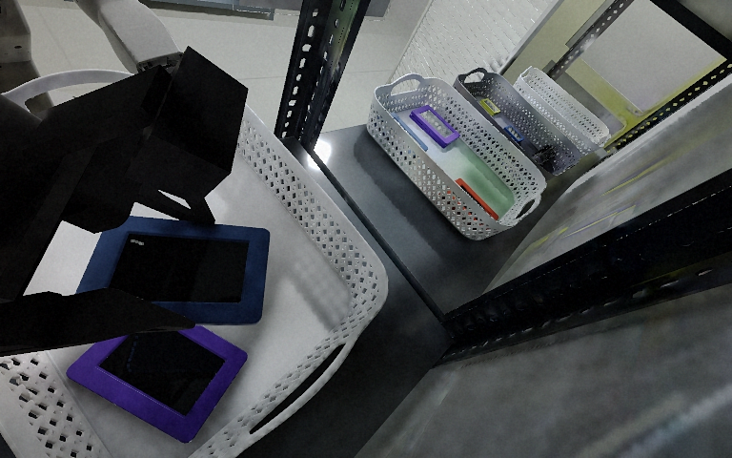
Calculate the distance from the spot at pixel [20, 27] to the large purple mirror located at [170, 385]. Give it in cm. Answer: 50.5
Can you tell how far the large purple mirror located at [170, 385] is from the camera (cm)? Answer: 23.8
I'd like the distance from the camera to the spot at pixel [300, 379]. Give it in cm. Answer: 24.6
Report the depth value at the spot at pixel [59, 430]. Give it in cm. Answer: 18.5
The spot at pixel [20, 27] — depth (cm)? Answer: 38.4
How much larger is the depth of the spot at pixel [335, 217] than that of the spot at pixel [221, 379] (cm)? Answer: 7.8
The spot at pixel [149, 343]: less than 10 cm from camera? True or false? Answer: False.
